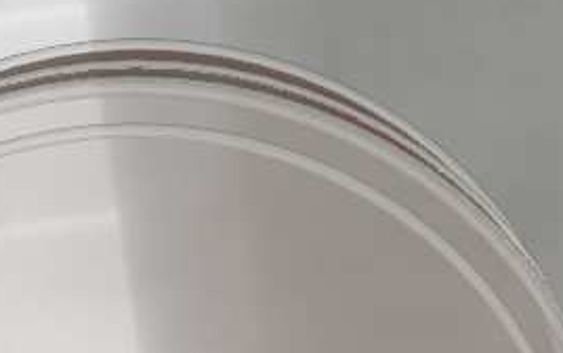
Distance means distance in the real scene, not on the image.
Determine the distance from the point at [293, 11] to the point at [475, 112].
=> 3.0 cm
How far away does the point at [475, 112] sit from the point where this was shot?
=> 23.0 cm
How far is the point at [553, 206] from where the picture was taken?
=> 23.4 cm
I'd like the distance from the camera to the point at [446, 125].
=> 23.1 cm
